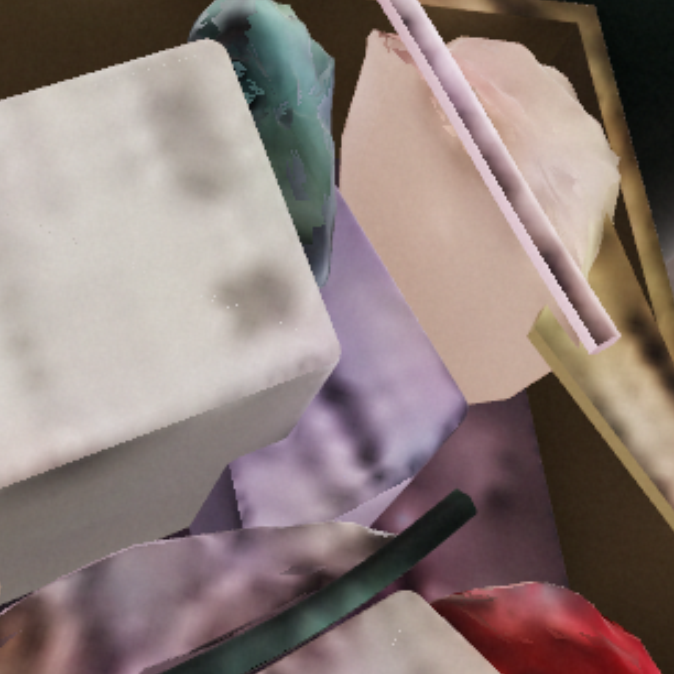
How far away does the surface at x=551, y=29 sit from the point where this was shot? roughly 339 millimeters
How far is the surface at x=131, y=29 to the surface at x=186, y=364? roughly 105 millimeters
need distance the surface at x=144, y=327 to the surface at x=446, y=23 roughly 123 millimeters
If I drew a straight line from the surface at x=479, y=120 to the surface at x=170, y=179, how long would it be? roughly 70 millimeters
From the camera, how far is the surface at x=131, y=29? roughly 322 millimeters
How much distance separates the camera from the surface at x=479, y=120? roughly 300 millimeters
Checking: how far is the surface at x=186, y=364 from my camera right now? roughly 249 millimeters
